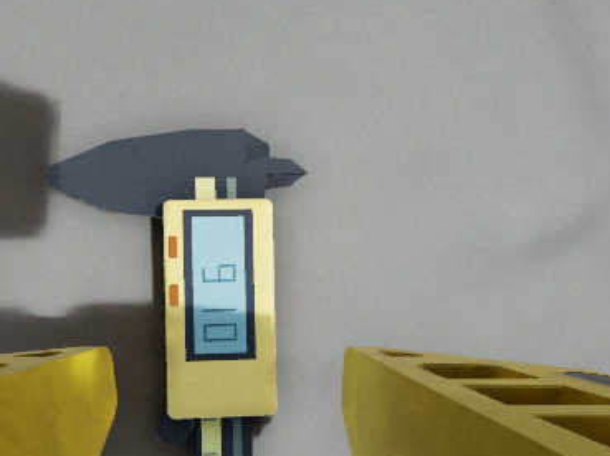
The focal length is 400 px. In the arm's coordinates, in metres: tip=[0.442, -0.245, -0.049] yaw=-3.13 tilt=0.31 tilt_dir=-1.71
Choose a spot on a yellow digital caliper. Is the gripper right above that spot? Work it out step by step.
Yellow digital caliper: at (238, 334)
Where the gripper would land: (233, 346)
Error right in the picture: about 0.002 m
Error up in the picture: about 0.004 m
Picture right, in the arm's axes = (cos(yaw), sin(yaw)) = (cos(-3.13), sin(-3.13)) = (-1.000, -0.012)
Picture up, in the arm's axes = (-sin(yaw), cos(yaw)) = (0.012, -1.000)
Move = error right * picture right + error up * picture up = 0.002 * (-1.000, -0.012) + 0.004 * (0.012, -1.000) = (-0.002, -0.004) m
Target = tip + move = (0.442, -0.245) + (-0.002, -0.004) = (0.440, -0.249) m
Length of the move = sqrt((-0.002)^2 + (-0.004)^2) = 0.004 m
Lined up (within 0.02 m)? 0.004 < 0.02, so yes
